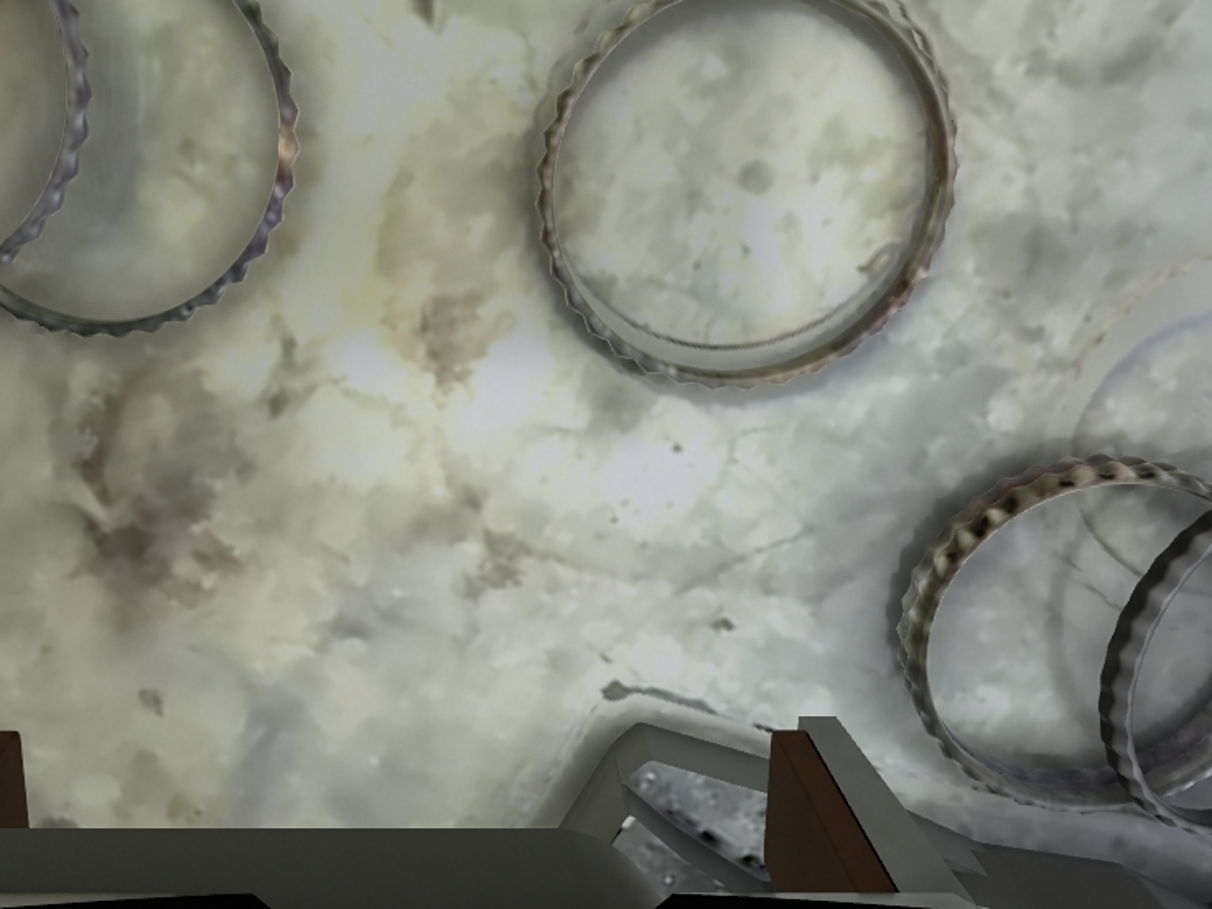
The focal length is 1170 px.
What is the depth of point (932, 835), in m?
0.205
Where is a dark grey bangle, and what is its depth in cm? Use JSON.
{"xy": [1142, 605], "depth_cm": 18.1}
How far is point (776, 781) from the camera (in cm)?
11.4
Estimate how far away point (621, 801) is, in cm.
19.1
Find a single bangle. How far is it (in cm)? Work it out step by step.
Position in the image: (941, 200)
Edges: (598, 336), (893, 20)
Span in the image = √((893 - 598)² + (336 - 20)²) = 432 px
Actual span ≈ 6.4 cm
Depth = focal length × actual span / span in the image = 1170 × 6.4 / 432 = 17.3 cm
